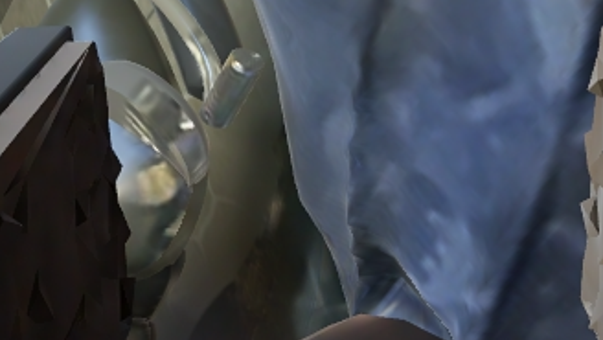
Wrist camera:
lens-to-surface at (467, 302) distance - 17 centimetres
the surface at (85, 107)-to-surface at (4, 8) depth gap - 155 centimetres
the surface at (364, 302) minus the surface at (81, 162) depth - 13 centimetres
